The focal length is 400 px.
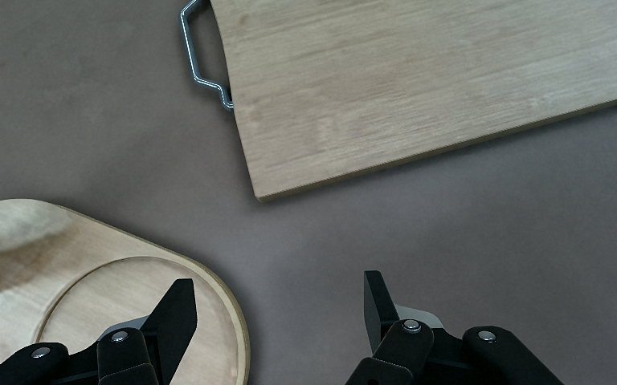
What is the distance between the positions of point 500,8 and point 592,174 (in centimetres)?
12.5

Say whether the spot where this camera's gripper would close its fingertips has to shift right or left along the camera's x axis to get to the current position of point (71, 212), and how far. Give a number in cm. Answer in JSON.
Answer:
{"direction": "left", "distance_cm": 13.5}

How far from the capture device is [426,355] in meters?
0.102

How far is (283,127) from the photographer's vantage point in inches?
9.99

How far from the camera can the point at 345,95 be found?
0.257 metres

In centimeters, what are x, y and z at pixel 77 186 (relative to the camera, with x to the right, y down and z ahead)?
(-15.5, -0.4, 26.8)

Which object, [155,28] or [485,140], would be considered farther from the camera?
[155,28]

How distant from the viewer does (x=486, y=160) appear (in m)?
0.264

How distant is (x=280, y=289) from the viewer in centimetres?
25.1

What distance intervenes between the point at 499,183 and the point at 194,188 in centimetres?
20.1

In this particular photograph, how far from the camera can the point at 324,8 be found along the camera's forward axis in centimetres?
27.0

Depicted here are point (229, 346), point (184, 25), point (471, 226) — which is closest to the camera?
point (229, 346)

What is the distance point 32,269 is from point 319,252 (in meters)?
0.174

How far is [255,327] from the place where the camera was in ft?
0.810

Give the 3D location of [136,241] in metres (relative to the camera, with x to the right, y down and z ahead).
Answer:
(-0.104, 0.030, 0.242)

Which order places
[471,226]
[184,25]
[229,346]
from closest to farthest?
[229,346] < [471,226] < [184,25]

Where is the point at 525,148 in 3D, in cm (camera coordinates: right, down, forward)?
(14.4, -2.9, 26.5)

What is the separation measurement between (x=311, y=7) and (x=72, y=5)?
0.179 meters

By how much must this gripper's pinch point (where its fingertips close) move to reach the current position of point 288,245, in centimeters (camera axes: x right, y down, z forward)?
(-0.2, -0.6, 9.3)

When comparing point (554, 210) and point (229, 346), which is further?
point (554, 210)

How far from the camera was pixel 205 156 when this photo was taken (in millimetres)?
270

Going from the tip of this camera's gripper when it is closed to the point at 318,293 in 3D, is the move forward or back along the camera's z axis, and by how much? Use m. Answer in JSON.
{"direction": "forward", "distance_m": 0.086}

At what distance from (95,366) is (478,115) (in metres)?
0.239

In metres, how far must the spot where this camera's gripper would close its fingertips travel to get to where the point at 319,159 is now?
0.106

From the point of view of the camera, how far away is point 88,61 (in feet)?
0.941

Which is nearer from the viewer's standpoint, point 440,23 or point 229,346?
point 229,346

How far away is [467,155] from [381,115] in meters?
0.065
